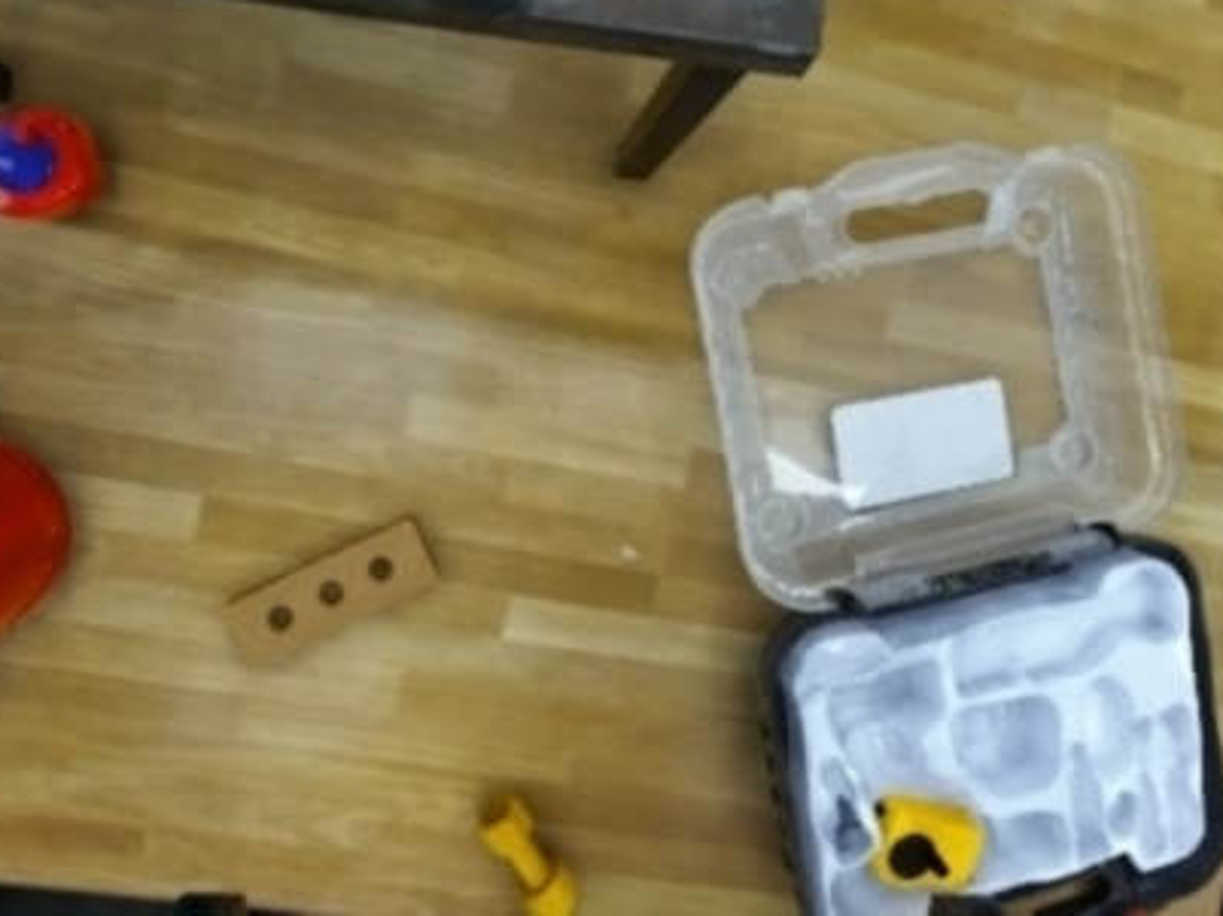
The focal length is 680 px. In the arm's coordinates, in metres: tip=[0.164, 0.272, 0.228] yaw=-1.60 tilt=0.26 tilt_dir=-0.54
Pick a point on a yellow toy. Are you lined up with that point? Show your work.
Yellow toy: pixel (923, 850)
Going straight down, the gripper lands at: (500, 478)
Gap right in the picture ≈ 0.247 m
Gap up in the picture ≈ -0.219 m
Picture right, in the arm's axes = (cos(yaw), sin(yaw)) = (cos(-1.60), sin(-1.60)) = (-0.029, -1.000)
Picture up, in the arm's axes = (-sin(yaw), cos(yaw)) = (1.000, -0.029)
Move = gap right · picture right + gap up · picture up = 0.247 · (-0.029, -1.000) + (-0.219) · (1.000, -0.029) = (-0.226, -0.241) m
New position = tip + move = (0.164, 0.272) + (-0.226, -0.241) = (-0.062, 0.031) m
Length of the move = √((-0.226)² + (-0.241)²) = 0.330 m
Lined up (within 0.02 m)? 0.330 ≥ 0.02, so no
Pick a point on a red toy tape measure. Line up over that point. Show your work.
Red toy tape measure: pixel (16, 168)
Going straight down, the gripper lands at: (500, 478)
Gap right in the picture ≈ -0.243 m
Gap up in the picture ≈ 0.167 m
Picture right, in the arm's axes = (cos(yaw), sin(yaw)) = (cos(-1.60), sin(-1.60)) = (-0.029, -1.000)
Picture up, in the arm's axes = (-sin(yaw), cos(yaw)) = (1.000, -0.029)
Move = gap right · picture right + gap up · picture up = -0.243 · (-0.029, -1.000) + 0.167 · (1.000, -0.029) = (0.174, 0.238) m
New position = tip + move = (0.164, 0.272) + (0.174, 0.238) = (0.338, 0.510) m
Length of the move = √(0.174² + 0.238²) = 0.295 m
Lined up to begin with (within 0.02 m)? 0.295 ≥ 0.02, so no
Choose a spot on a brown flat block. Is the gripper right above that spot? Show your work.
Brown flat block: pixel (415, 558)
Going straight down, the gripper lands at: (500, 478)
Gap right in the picture ≈ -0.050 m
Gap up in the picture ≈ -0.043 m
Picture right, in the arm's axes = (cos(yaw), sin(yaw)) = (cos(-1.60), sin(-1.60)) = (-0.029, -1.000)
Picture up, in the arm's axes = (-sin(yaw), cos(yaw)) = (1.000, -0.029)
Move = gap right · picture right + gap up · picture up = -0.050 · (-0.029, -1.000) + (-0.043) · (1.000, -0.029) = (-0.042, 0.051) m
New position = tip + move = (0.164, 0.272) + (-0.042, 0.051) = (0.122, 0.323) m
Length of the move = √((-0.042)² + 0.051²) = 0.066 m
Lined up (within 0.02 m)? 0.066 ≥ 0.02, so no
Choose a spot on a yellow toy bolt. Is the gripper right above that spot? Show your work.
Yellow toy bolt: pixel (558, 899)
Going straight down, the gripper lands at: (500, 478)
Gap right in the picture ≈ 0.032 m
Gap up in the picture ≈ -0.236 m
Picture right, in the arm's axes = (cos(yaw), sin(yaw)) = (cos(-1.60), sin(-1.60)) = (-0.029, -1.000)
Picture up, in the arm's axes = (-sin(yaw), cos(yaw)) = (1.000, -0.029)
Move = gap right · picture right + gap up · picture up = 0.032 · (-0.029, -1.000) + (-0.236) · (1.000, -0.029) = (-0.237, -0.025) m
New position = tip + move = (0.164, 0.272) + (-0.237, -0.025) = (-0.073, 0.247) m
Length of the move = √((-0.237)² + (-0.025)²) = 0.238 m
Lined up (within 0.02 m)? 0.238 ≥ 0.02, so no
